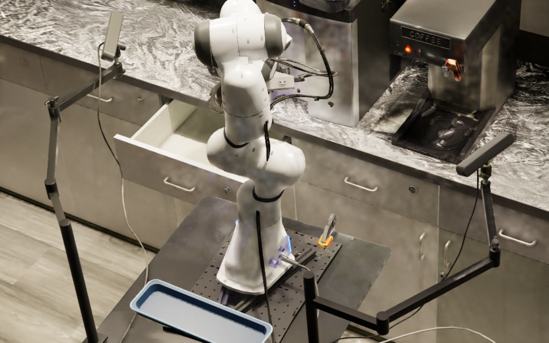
[request] Order the point at column 7, row 99 and the clamp located at column 321, row 242 by distance to the camera: which is closest?
[reply] clamp located at column 321, row 242
[request] What's the spatial distance between the point at column 17, row 289 and the coffee machine located at column 460, row 113? I need it in m. Roughly is fine. Digits only.
[reply] 1.7
[request] What is the direct line distance between the point at column 139, row 291 and the clamp located at column 321, row 242? I need it in m. Roughly is fine. Digits only.
[reply] 0.5
[request] If I'm looking through this camera, how far away is the coffee machine located at column 460, row 113? I need it in m. Roughly is fine. Digits only.
[reply] 3.6
